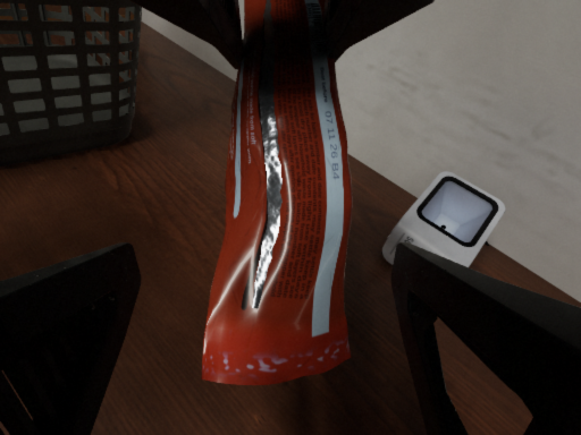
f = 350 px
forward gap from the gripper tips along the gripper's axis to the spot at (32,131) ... 301 mm
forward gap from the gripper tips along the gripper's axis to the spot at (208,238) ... 253 mm
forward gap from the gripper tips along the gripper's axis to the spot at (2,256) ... 180 mm
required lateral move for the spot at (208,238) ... Left
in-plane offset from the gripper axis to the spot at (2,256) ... 255 mm left / 128 mm down
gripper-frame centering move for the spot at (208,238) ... 86 mm left / 156 mm down
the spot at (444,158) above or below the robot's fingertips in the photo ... Above
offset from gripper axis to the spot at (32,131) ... 276 mm left / 48 mm down
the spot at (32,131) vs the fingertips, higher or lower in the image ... Higher
